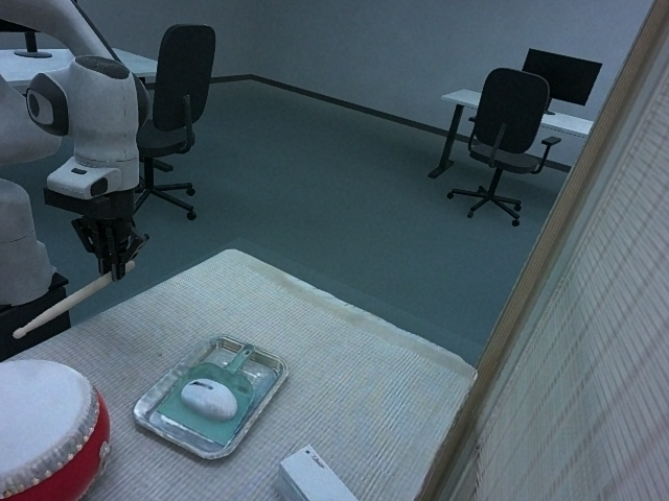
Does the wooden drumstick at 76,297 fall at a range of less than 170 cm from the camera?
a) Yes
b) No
a) Yes
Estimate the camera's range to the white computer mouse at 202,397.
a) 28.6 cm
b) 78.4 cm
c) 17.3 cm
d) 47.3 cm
b) 78.4 cm
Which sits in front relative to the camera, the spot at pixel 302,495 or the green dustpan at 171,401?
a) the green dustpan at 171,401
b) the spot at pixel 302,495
b) the spot at pixel 302,495
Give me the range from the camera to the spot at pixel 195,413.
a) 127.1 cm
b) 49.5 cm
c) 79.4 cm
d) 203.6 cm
c) 79.4 cm
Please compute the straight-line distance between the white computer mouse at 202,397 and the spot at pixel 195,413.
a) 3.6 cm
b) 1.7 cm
a) 3.6 cm
